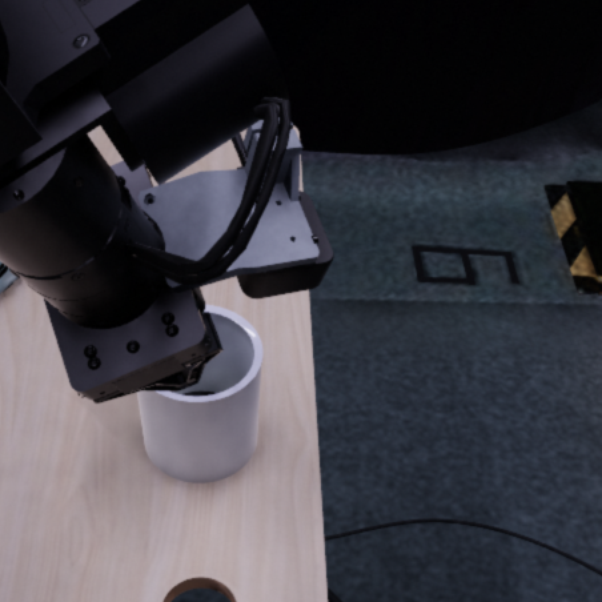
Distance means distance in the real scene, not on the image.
Operator: Could you work out the distance between the spot at (96,288) and the spot at (389,113)? No need to be exact. Answer in a sentence.
Robot: As the crow flies, the spot at (96,288) to the spot at (389,113) is 1.60 metres.
Operator: Between the spot at (287,393) and the spot at (465,446), what's the distance? No need to be exact. Answer in a sentence.
Robot: In the real scene, the spot at (287,393) and the spot at (465,446) are separated by 0.80 metres, point to point.
Operator: Please estimate how far the spot at (52,318) lies from the spot at (508,480). No need to be exact. Answer in a sentence.
Robot: The spot at (52,318) and the spot at (508,480) are 1.09 metres apart.
Operator: Please identify which of the spot at (465,446) and the spot at (287,393) is nearest the camera. Answer in a sentence.
Robot: Of the spot at (465,446) and the spot at (287,393), the one in front from the camera's view is the spot at (287,393).
Operator: Depth-wise, the spot at (52,318) or the spot at (508,480): which comes first? Answer in a sentence.
Robot: The spot at (52,318) and the spot at (508,480) differ in depth, and the closer of them is the spot at (52,318).
Operator: Is the spot at (389,113) or is the spot at (96,288) the farther one from the camera? Answer in a sentence.
Robot: Comparing how far the spot at (389,113) and the spot at (96,288) are from the camera, the farther is the spot at (389,113).
Operator: Does the spot at (36,240) lie beyond 0.6 metres of the camera? (yes/no)
Robot: No
